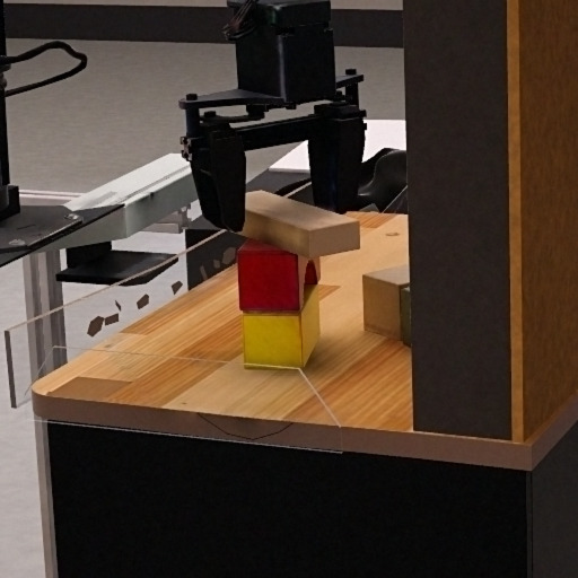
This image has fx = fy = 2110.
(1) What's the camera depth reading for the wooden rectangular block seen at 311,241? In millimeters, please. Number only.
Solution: 983
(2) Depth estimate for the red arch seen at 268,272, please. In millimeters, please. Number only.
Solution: 1006
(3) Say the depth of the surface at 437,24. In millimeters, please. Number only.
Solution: 873
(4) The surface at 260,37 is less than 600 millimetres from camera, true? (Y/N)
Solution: N
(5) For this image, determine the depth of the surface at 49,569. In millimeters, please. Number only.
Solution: 1545
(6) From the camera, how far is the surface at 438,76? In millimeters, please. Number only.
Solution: 879
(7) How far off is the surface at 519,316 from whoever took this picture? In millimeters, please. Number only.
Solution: 890
